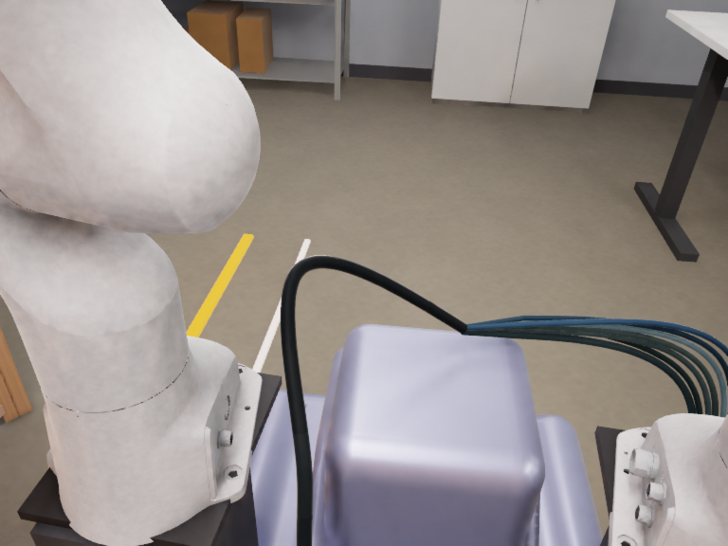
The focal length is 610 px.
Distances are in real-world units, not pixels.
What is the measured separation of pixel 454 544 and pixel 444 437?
12.3 centimetres

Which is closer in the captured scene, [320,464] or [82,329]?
[82,329]

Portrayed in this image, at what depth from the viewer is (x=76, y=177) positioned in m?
0.310

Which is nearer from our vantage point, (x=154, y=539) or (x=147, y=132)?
(x=147, y=132)

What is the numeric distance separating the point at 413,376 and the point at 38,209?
39.8 cm

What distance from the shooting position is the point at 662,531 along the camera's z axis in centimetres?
45.5

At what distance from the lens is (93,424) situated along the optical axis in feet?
1.437

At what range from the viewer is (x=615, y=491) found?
0.548 meters

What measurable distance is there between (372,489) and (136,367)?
0.259 m

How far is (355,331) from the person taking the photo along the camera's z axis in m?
0.699

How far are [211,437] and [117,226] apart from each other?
0.805ft

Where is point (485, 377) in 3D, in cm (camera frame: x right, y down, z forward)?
(12.7, 10.9, 63.7)

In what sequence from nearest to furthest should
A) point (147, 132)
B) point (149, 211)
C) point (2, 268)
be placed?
point (147, 132), point (149, 211), point (2, 268)

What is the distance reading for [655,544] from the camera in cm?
46.2

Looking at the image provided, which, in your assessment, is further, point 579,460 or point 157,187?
point 579,460

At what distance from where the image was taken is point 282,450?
1.015m

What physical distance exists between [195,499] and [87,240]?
0.238m

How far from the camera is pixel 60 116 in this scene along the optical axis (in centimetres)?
29.1

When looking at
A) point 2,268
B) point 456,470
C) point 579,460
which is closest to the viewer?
point 2,268

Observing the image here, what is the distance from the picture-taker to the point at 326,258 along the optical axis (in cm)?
53.3

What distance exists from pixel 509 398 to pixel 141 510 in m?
0.353

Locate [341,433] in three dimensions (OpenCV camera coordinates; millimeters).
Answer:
(-21, 151, 573)

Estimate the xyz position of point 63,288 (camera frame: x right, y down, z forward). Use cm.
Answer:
(-19.2, 1.0, 39.0)
